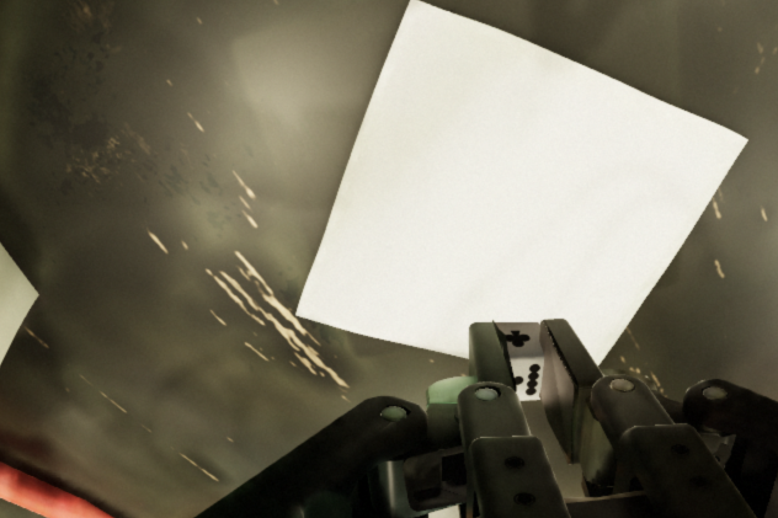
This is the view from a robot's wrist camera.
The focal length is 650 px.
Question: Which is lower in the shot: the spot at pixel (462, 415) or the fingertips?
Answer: the spot at pixel (462, 415)

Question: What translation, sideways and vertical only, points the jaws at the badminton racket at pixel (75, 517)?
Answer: left 11 inches, down 8 inches

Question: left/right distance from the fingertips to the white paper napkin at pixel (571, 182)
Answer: right 2 inches

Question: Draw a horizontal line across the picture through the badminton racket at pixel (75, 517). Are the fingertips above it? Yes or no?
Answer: yes

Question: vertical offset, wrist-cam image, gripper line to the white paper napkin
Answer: up 1 inch

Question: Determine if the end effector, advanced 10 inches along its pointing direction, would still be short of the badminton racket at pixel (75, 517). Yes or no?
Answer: no

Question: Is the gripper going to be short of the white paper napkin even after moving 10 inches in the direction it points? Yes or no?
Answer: no

